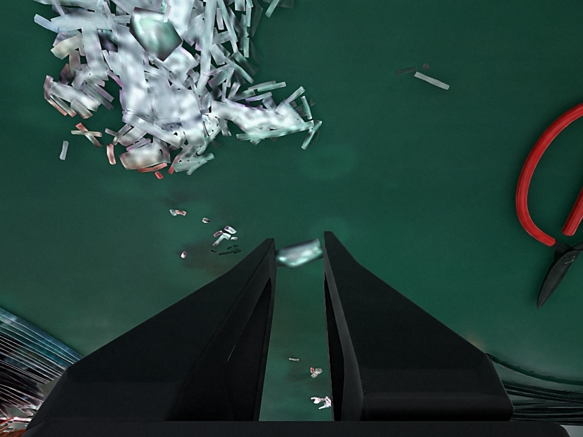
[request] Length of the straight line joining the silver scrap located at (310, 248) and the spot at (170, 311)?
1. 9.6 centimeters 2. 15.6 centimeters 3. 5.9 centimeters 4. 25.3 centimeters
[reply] 3
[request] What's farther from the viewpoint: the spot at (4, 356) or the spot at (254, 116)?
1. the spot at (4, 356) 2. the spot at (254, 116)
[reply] 1
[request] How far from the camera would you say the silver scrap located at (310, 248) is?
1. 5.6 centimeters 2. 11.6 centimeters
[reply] 2
